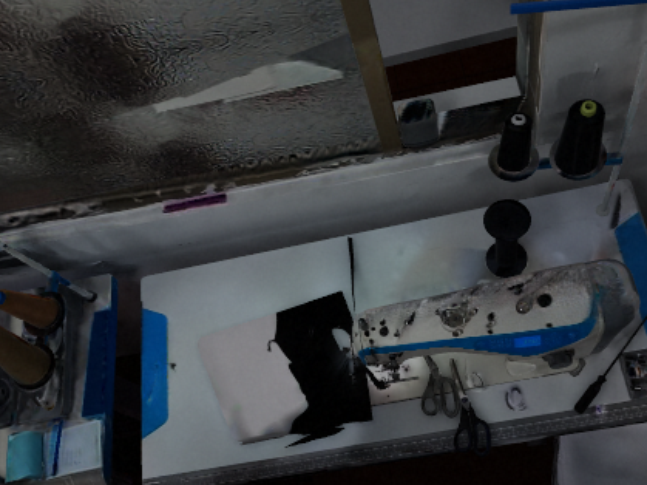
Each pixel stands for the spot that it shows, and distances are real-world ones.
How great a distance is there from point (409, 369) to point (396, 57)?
0.858 m

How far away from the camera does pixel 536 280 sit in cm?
127.1

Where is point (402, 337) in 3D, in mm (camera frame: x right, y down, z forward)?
(150, 181, 1284)

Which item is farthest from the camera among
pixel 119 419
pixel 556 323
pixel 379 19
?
pixel 119 419

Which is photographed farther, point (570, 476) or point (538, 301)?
point (570, 476)

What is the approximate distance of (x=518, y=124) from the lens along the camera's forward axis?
1.264 metres

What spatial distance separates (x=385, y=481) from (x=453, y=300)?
1049mm

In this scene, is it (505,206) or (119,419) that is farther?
(119,419)

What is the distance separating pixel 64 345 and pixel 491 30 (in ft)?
4.386

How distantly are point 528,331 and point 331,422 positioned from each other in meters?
0.484

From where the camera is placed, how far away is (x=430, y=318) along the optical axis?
1.286 meters

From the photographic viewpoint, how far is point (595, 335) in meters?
1.262

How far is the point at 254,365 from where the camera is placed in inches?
61.54

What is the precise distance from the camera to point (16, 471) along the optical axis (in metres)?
1.539

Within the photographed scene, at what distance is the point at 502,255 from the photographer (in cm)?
146.2

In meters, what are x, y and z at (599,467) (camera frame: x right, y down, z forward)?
(0.596, 0.484, 1.425)

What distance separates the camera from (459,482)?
6.776ft

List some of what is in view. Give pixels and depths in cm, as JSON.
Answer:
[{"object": "white sewing machine", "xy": [414, 328], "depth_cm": 128.5}, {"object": "brown thread cone", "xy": [34, 312], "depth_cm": 147.8}, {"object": "thread stand", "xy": [547, 162], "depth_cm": 134.3}]
